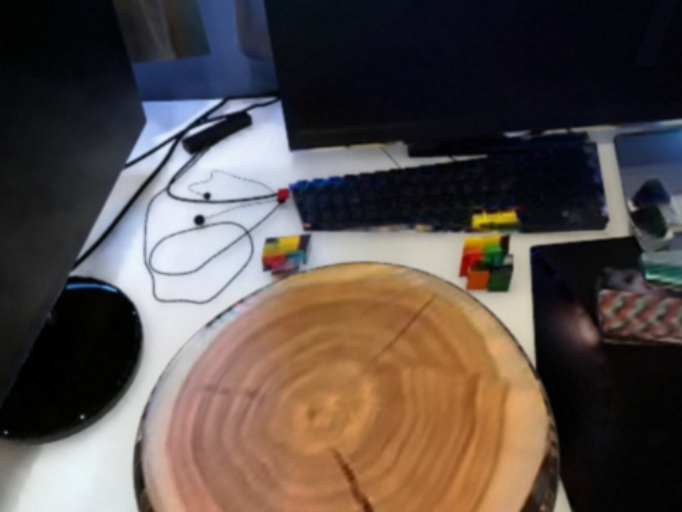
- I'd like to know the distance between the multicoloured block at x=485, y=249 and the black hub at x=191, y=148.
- roughly 43.0 centimetres
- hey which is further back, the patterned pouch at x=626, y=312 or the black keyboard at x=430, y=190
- the black keyboard
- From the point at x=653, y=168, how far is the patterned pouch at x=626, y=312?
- roughly 26.8 centimetres
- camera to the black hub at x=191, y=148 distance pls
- roughly 95.8 centimetres
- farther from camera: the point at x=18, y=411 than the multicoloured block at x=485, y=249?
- no
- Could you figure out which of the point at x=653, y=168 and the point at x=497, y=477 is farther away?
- the point at x=653, y=168
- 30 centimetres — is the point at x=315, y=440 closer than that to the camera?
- no
